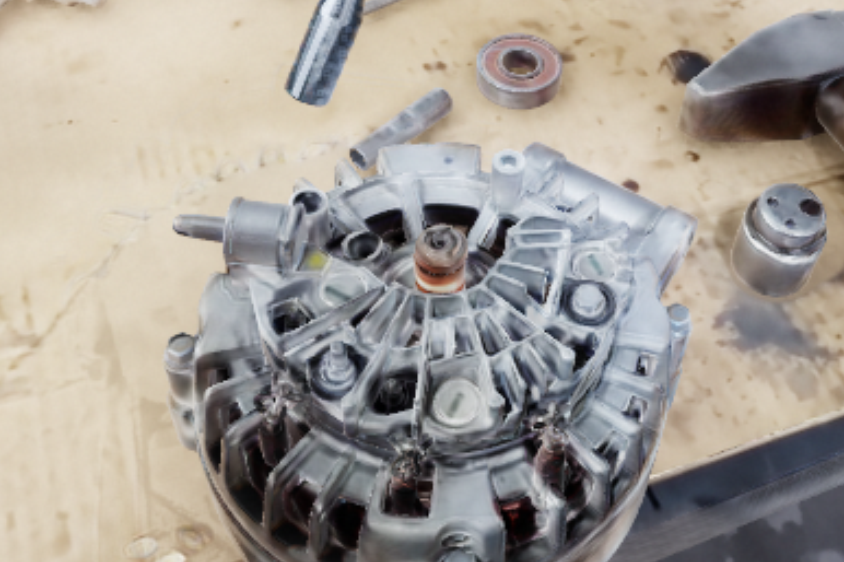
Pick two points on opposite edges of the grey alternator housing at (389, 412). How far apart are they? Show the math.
True size ~ 13.0 cm
Edges: (170, 412), (666, 412)
Size in pixels = 666 - 170 = 496 px
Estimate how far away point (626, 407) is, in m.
0.28
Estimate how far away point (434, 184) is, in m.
0.32
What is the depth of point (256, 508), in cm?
27.2
